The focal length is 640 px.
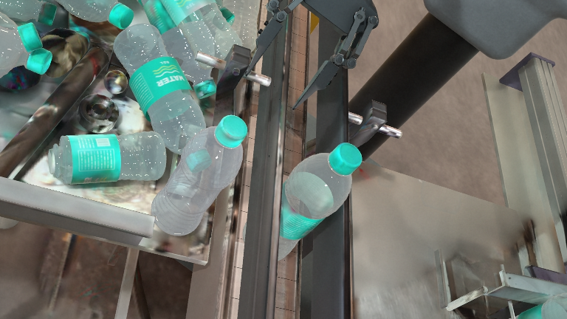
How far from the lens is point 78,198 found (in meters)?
0.690

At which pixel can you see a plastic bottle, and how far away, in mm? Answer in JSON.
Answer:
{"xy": [101, 155], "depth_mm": 761}

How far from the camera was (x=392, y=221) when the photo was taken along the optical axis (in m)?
1.114

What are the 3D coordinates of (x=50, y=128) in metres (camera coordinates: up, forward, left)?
(0.039, 0.789, 0.287)

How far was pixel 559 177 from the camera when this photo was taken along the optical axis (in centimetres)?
124.1

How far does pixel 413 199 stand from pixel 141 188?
1.773ft

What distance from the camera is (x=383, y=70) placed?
1404 millimetres

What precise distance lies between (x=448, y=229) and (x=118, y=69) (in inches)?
25.52

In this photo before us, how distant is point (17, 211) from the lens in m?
0.725

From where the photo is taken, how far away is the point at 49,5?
85.5cm

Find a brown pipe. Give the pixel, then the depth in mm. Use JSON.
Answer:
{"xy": [49, 110], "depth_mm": 792}

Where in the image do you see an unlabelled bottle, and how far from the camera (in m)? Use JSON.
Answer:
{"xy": [201, 173], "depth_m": 0.689}

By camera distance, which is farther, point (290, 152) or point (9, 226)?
point (9, 226)

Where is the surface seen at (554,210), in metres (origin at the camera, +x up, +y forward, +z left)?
(-0.097, 1.230, -0.520)

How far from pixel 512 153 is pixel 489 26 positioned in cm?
31.8

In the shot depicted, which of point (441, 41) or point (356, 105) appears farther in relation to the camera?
point (356, 105)

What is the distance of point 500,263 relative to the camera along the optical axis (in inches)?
46.45

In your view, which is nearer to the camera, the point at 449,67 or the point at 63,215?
the point at 63,215

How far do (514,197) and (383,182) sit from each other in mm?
323

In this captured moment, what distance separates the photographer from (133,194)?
817mm
